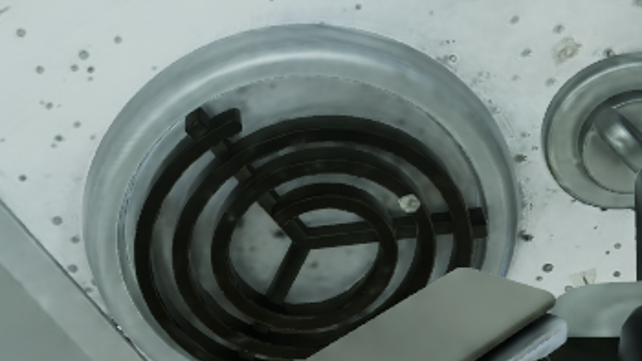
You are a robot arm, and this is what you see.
Say the depth of the spot at column 191, row 220.
(1) 44.3 centimeters
(2) 20.5 centimeters
Answer: 1
Estimate how far from the lens the spot at column 547, row 43 is.
(1) 278.1 centimeters
(2) 81.5 centimeters
(3) 150.6 centimeters
(4) 44.1 centimeters
Answer: 4
In this photo, does the spot at column 380, row 321 lie less than 30 centimeters from the point the shot was taken from?
(1) No
(2) Yes
Answer: 2
